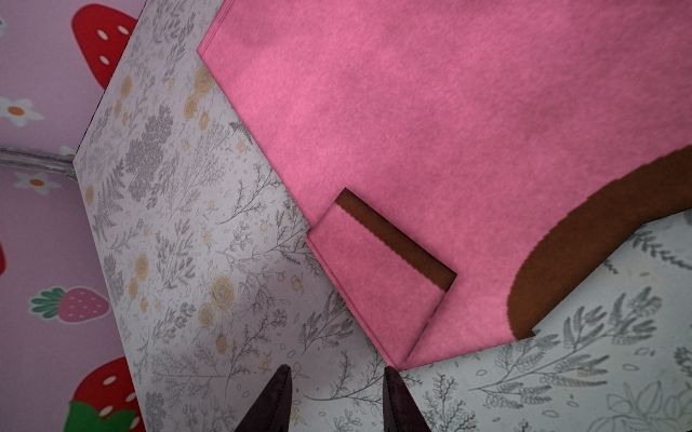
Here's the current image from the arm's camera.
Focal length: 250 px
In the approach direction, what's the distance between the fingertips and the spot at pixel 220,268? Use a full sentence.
Along where the gripper points, the separation between its tips and the spot at pixel 220,268 is 18.4 cm.
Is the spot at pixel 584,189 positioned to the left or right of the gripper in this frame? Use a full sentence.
For alignment with the spot at pixel 584,189, the direction of travel is right.
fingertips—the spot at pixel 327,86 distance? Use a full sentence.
The Euclidean distance from the gripper fingertips to the spot at pixel 327,86 is 22.0 cm.
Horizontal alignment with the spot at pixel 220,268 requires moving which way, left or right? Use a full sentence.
Horizontally, the spot at pixel 220,268 is offset from the gripper to the left.
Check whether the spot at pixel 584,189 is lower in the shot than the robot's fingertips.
No.
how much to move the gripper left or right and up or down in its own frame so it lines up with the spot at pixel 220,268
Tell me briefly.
You'd move 14.4 cm to the left and 7.7 cm down.
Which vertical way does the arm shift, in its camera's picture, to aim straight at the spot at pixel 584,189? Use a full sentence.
To face the spot at pixel 584,189 head-on, the arm should shift in its camera frame up.
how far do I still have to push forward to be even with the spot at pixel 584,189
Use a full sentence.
Counting only the direction the gripper points, the spot at pixel 584,189 is ahead of the jaw tips by 7.7 cm.
